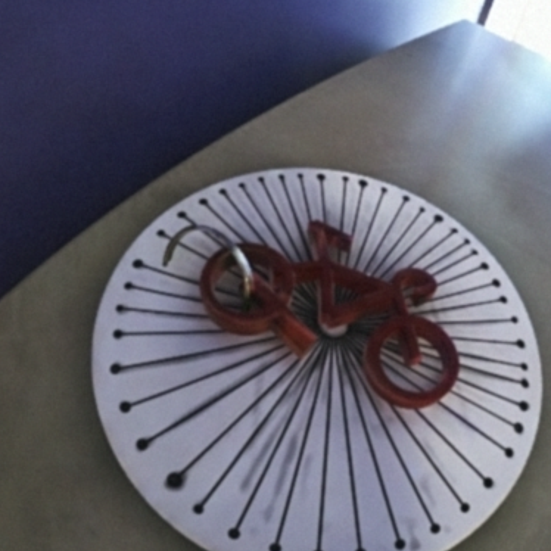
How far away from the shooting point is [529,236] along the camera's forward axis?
11.4 centimetres

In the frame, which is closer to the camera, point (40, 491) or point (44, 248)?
point (40, 491)

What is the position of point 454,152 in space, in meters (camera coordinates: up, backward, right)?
(0.049, -0.138, 0.070)

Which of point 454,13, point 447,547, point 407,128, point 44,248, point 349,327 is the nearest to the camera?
point 447,547

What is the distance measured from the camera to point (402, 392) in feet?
0.228

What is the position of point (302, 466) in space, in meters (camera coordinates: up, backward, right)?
(-0.034, -0.064, 0.004)

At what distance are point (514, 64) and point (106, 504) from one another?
1.100 feet

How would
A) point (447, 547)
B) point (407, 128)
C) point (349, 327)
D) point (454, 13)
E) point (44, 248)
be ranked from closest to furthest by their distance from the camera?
point (447, 547) < point (349, 327) < point (44, 248) < point (407, 128) < point (454, 13)

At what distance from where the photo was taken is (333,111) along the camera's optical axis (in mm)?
147

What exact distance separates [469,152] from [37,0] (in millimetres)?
157

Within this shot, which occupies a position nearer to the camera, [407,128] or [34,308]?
[34,308]

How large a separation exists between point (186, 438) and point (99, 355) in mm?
25

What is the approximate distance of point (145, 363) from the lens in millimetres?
74

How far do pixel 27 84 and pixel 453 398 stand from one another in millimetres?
125

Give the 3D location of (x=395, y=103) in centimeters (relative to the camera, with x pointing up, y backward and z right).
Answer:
(7.6, -15.7, 5.2)

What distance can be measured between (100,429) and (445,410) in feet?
0.232

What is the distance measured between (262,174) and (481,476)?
9.3 cm

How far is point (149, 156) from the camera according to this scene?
5.34 inches

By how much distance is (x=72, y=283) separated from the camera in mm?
93

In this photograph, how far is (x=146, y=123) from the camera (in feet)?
0.407

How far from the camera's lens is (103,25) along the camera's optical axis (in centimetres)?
8.6

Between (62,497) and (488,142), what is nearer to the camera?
(62,497)

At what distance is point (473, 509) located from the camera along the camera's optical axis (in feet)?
0.192
